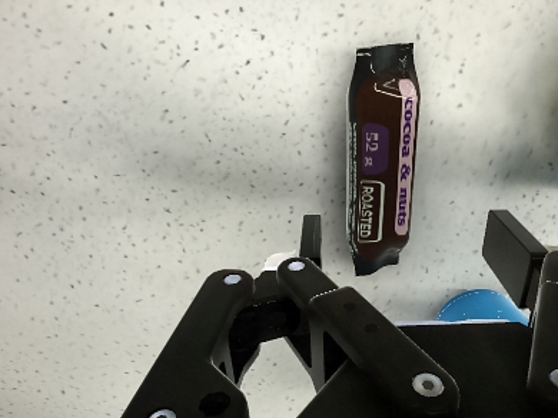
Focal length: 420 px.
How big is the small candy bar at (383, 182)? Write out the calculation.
Actual size ~ 12.4 cm
Edge pixels: (383, 46), (383, 267)
Size in the image = 267 - 46 = 221 px
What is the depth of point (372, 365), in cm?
8.2
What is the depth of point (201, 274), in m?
0.275
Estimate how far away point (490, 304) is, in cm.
26.0
